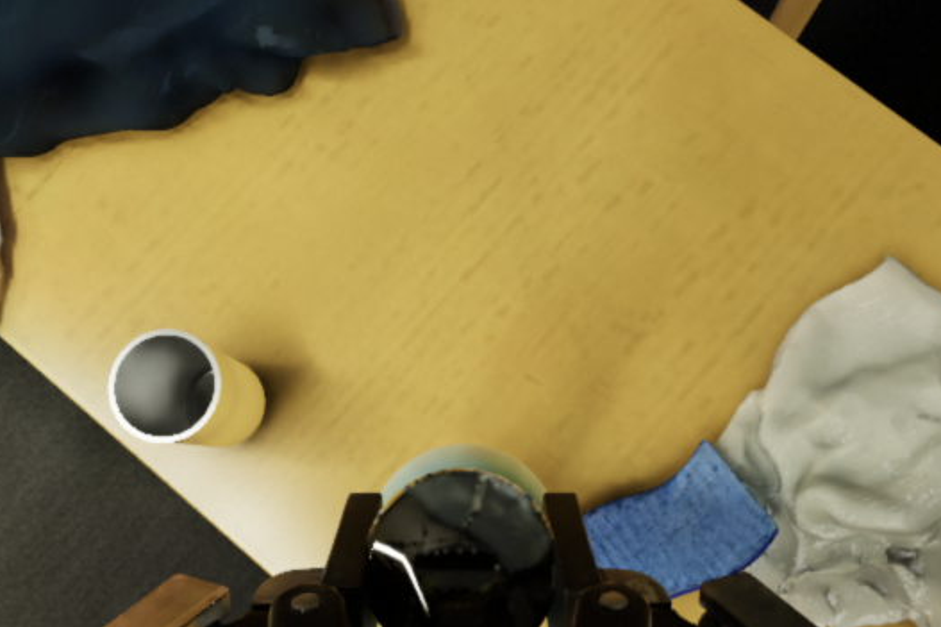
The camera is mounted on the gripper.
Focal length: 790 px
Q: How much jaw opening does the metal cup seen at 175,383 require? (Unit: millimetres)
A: To fit around the metal cup seen at 175,383, the fingers should spread 55 millimetres.
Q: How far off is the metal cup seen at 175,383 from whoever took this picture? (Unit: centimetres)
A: Looking through the camera, the metal cup seen at 175,383 is about 46.1 centimetres away.
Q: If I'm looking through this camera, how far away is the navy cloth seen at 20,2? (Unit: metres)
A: Measured from the camera, the navy cloth seen at 20,2 is 0.440 metres away.
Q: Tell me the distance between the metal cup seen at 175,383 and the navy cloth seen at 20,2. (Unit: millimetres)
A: The navy cloth seen at 20,2 lies at a distance from the metal cup seen at 175,383 of about 227 millimetres.
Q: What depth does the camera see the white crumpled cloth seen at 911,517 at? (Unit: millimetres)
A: The white crumpled cloth seen at 911,517 has a depth from the camera of 388 millimetres.
